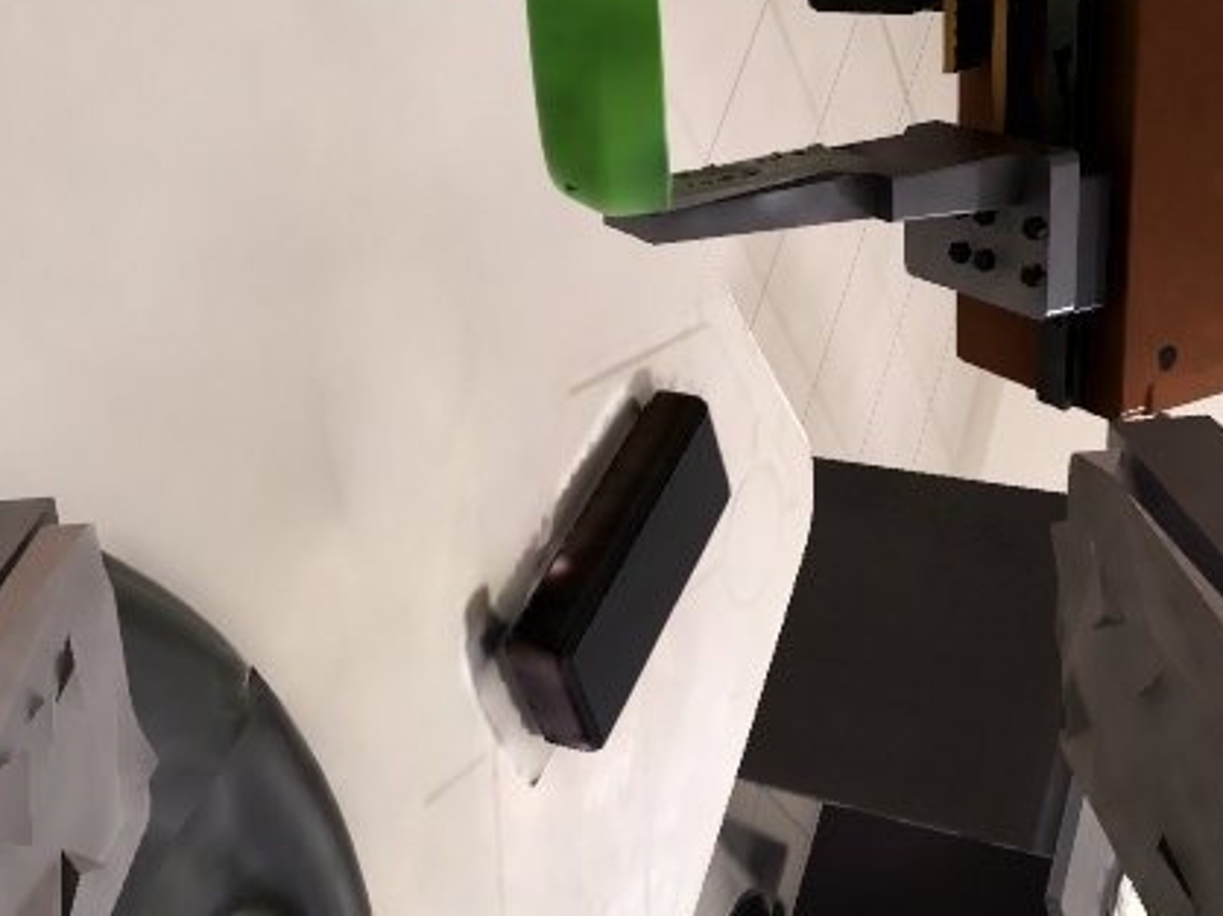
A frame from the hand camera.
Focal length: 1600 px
[request] longest dimension the black flat case
[reply] It's about 148 millimeters long.
[request] Compute the depth of the black flat case in camera coordinates.
[reply] The black flat case sits about 610 millimeters away.
